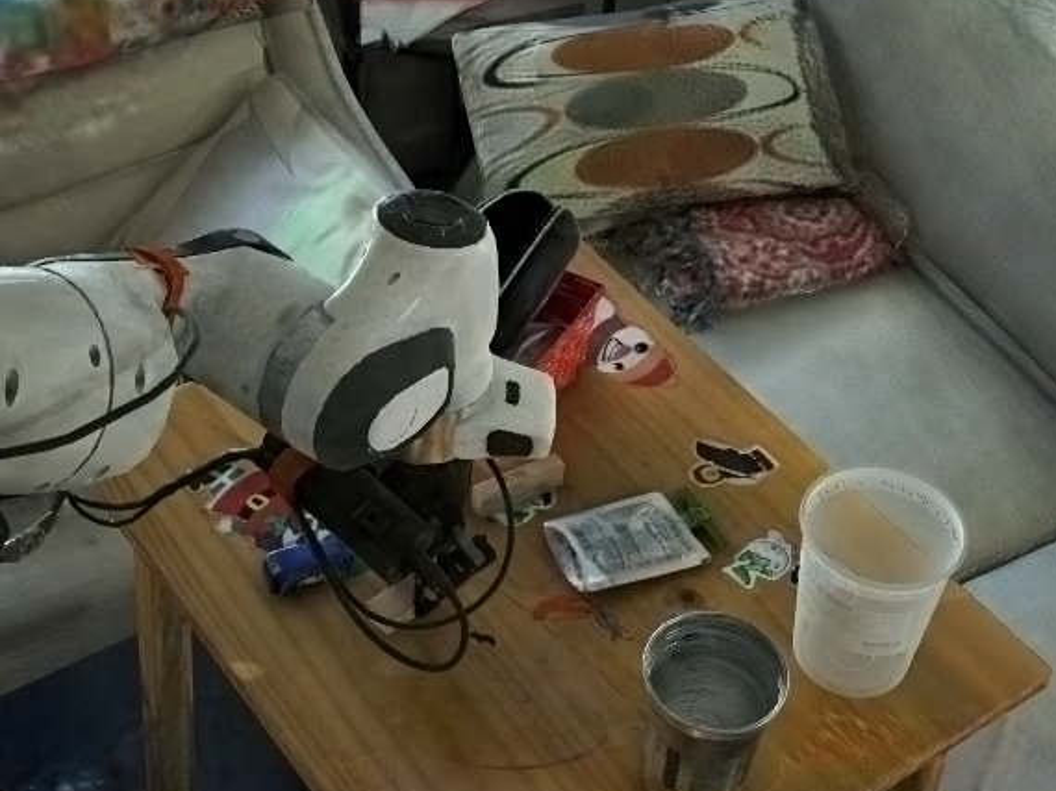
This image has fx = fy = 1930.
The physical length of the translucent plastic tub @ (892, 515) comes to roughly 0.17 m.
The span of the translucent plastic tub @ (892, 515) from edge to edge is 0.10 m.
A straight line from the red patterned fabric @ (754, 245) to the metal can @ (716, 712) would be 1.30 m long.
The camera sees the red patterned fabric @ (754, 245) at a depth of 2.56 m.
Looking through the camera, the translucent plastic tub @ (892, 515) is about 1.40 m away.
